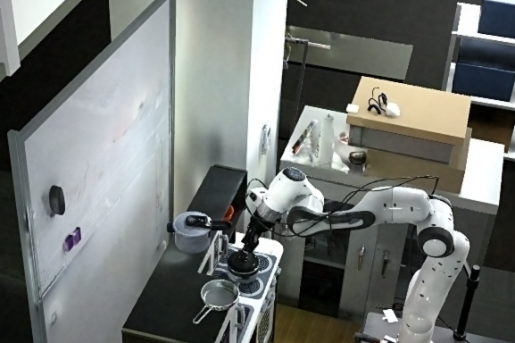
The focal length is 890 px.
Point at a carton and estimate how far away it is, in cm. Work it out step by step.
Location: (435, 107)
Edge pixels: (353, 100), (467, 121)
Apparent size = sqrt((467 - 353)^2 + (121 - 100)^2) = 116 px
Physical size ≈ 46.7 cm
Depth = focal length * physical size / apparent size = 890 * 46.7 / 116 = 358.3 cm
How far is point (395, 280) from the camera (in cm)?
393.8
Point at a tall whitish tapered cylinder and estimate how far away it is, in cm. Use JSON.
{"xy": [328, 129], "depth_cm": 365.5}
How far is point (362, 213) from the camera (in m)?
2.62
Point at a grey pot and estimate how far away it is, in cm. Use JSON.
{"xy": [204, 243], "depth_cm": 297.1}
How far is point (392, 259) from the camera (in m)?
3.88
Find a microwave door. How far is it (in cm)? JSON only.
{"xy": [210, 267], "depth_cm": 309.8}
